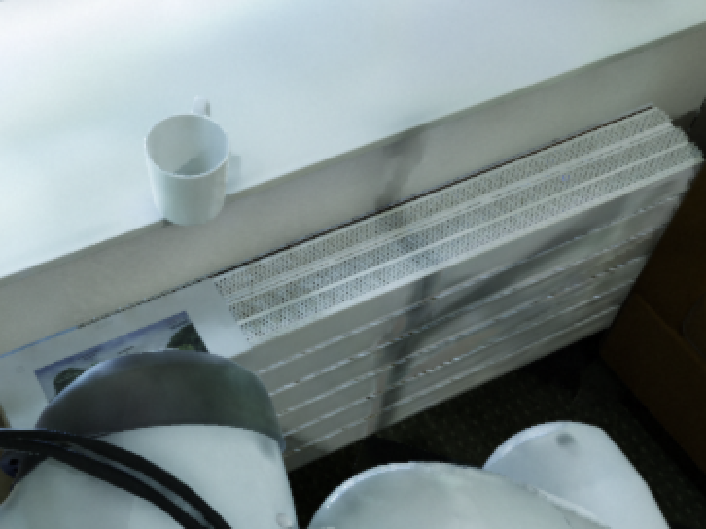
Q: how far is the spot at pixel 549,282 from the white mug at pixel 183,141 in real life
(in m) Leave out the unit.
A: 0.68
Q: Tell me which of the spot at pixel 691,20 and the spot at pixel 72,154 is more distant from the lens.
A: spot at pixel 691,20
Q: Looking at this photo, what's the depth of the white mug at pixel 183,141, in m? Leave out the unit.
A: 1.25
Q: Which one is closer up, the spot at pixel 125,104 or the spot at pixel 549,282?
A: spot at pixel 125,104
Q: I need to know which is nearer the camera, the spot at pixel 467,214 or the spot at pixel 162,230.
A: spot at pixel 162,230
